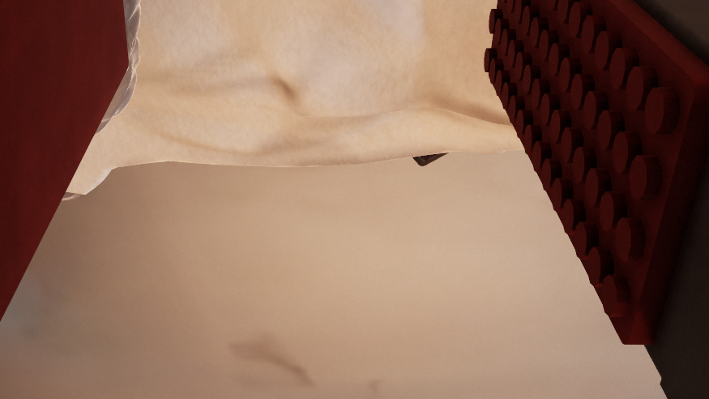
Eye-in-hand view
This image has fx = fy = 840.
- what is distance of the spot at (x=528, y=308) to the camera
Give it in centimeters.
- 149.7 centimeters
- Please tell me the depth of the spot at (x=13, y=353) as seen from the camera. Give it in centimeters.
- 154.1 centimeters
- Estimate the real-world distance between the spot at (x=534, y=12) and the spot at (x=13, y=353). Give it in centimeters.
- 162.0 centimeters
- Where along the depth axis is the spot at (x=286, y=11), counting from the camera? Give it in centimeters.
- 28.8 centimeters
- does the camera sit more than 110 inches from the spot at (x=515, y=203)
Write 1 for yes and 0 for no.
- 0
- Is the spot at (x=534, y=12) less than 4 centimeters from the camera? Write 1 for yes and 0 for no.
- 0
